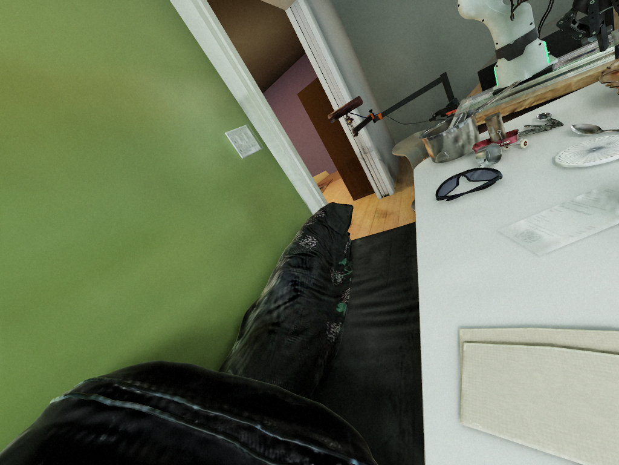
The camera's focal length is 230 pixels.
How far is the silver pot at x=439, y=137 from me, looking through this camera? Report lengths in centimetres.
The silver pot at x=439, y=137 sits about 74.3 centimetres away.

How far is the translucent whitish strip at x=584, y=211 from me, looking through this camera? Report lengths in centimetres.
The translucent whitish strip at x=584, y=211 sits about 35.1 centimetres away.

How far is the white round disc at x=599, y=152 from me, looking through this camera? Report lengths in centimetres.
The white round disc at x=599, y=152 sits about 42.6 centimetres away.

